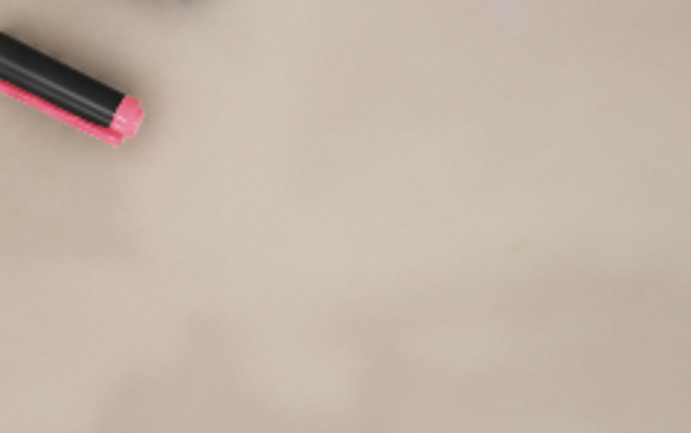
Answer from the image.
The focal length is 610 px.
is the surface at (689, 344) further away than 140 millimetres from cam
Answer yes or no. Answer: Yes
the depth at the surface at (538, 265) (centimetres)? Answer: About 17.0 centimetres.
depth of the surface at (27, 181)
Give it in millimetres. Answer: About 144 millimetres from the camera.
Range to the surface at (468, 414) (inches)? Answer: Maybe 7.1 inches.
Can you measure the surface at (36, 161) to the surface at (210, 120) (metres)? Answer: My estimate is 0.045 metres.
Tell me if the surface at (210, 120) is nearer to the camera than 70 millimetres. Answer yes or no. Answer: No
